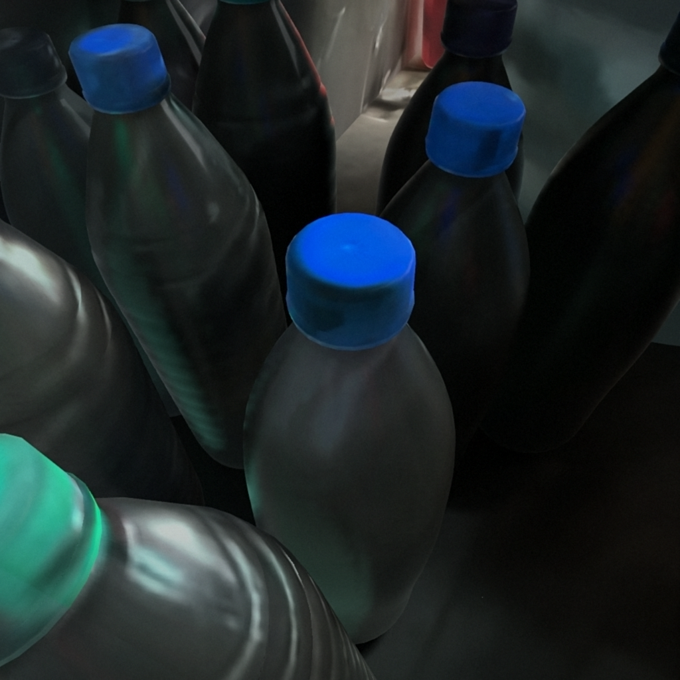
nearer to lens (the clear blue-capped bottle at pixel <359, 528> / pixel <340, 321>) ... pixel <340, 321>
measured depth of pixel <655, 327> ... 24.4 cm
pixel <415, 188> vs pixel <645, 66> farther ... pixel <645, 66>
lens-to-pixel <313, 226> distance ... 11.7 cm
pixel <276, 105> distance from lens ... 23.5 cm
Euclidean the clear blue-capped bottle at pixel <359, 528>–pixel <655, 327> ... 18.8 cm
